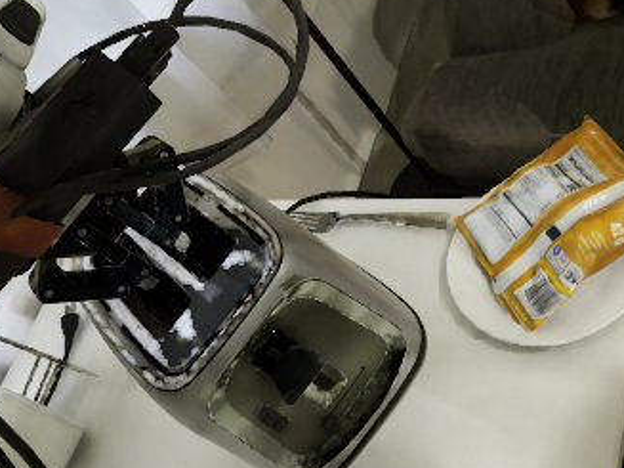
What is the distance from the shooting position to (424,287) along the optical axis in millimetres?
618

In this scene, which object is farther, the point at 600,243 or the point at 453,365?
the point at 453,365

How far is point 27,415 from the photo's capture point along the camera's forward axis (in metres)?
0.707

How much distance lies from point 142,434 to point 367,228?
13.15 inches

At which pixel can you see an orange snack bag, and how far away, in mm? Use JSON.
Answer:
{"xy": [611, 211], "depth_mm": 500}

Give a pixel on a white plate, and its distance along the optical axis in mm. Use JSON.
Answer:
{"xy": [602, 306], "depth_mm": 505}

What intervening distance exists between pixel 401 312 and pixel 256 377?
13.1 cm

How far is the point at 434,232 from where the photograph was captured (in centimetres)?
64.5

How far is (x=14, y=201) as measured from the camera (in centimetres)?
29.7

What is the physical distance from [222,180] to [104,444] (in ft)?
1.345

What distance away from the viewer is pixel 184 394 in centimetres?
40.7

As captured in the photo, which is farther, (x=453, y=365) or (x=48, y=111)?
(x=453, y=365)

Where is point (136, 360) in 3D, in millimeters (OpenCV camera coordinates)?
(-116, 83, 438)

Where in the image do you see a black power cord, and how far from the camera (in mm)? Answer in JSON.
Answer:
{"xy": [69, 329], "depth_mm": 875}

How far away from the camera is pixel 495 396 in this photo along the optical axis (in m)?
0.527

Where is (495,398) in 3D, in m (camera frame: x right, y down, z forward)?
(0.148, 0.132, 0.526)

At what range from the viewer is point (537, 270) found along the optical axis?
0.533m

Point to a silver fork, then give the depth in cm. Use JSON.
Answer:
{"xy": [420, 218], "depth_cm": 65.3}

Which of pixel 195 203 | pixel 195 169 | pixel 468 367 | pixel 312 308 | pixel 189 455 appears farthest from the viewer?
pixel 189 455

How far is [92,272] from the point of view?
45.9 centimetres

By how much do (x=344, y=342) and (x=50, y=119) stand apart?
246mm
